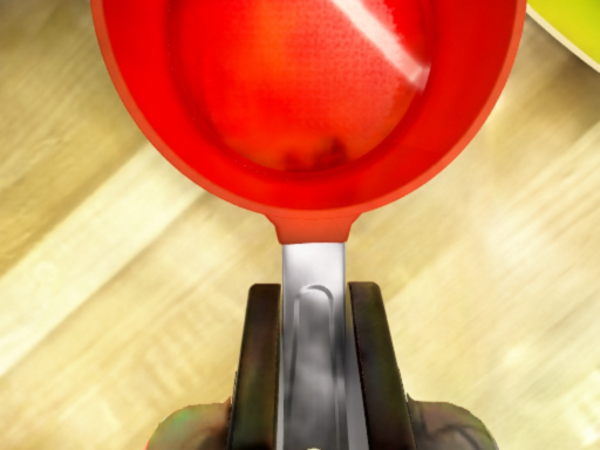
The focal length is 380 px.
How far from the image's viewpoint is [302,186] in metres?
0.093

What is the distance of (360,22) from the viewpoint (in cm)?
9.4

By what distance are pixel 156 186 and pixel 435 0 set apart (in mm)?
105

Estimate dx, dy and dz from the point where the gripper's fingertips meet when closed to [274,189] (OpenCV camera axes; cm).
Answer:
(-0.9, -2.9, 0.1)

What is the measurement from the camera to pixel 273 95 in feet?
0.317

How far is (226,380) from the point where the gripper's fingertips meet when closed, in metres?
0.082

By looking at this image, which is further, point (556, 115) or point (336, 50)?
point (556, 115)

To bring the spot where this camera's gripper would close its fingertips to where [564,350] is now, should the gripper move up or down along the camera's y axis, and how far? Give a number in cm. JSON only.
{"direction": "down", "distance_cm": 3.0}

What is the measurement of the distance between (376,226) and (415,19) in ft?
0.235

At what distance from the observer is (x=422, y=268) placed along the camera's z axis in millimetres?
147

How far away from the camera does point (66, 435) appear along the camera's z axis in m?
0.150

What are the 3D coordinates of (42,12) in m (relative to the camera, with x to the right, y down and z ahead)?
(-0.088, -0.073, 0.129)

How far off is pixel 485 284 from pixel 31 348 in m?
0.178

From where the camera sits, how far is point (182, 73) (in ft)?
0.309

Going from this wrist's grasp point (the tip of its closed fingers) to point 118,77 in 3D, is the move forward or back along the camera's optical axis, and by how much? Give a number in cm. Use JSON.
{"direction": "back", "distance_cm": 2.2}

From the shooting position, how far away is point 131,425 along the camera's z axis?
0.494 feet

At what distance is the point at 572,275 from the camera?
149 mm

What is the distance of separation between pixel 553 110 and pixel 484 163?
32mm

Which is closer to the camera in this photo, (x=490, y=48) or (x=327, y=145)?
(x=490, y=48)

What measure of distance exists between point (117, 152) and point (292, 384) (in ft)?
0.338

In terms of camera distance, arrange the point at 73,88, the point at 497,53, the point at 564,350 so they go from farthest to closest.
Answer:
the point at 564,350 > the point at 73,88 > the point at 497,53

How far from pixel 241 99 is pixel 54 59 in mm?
83

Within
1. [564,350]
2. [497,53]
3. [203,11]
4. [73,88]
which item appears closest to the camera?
[497,53]

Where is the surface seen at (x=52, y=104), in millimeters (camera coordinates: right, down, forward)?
(-87, -42, 133)

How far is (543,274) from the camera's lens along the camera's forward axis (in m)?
0.149

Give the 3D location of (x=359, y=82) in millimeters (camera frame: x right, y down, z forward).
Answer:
(15, -37, 97)

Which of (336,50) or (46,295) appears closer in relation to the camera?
(336,50)
